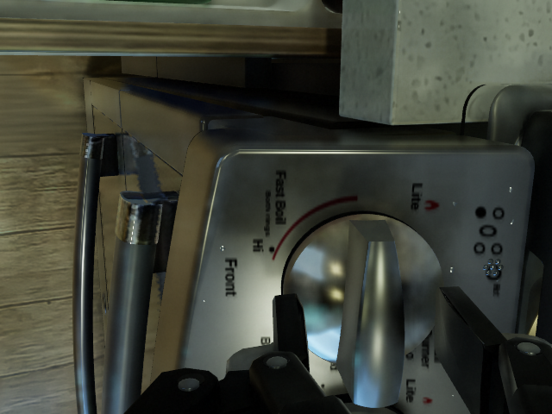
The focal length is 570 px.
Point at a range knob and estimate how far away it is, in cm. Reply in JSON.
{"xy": [334, 271], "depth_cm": 17.7}
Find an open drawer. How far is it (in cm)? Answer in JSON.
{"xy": [77, 36], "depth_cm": 22.0}
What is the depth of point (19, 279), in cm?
104.1
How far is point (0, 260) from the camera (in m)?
1.02
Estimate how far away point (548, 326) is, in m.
0.20
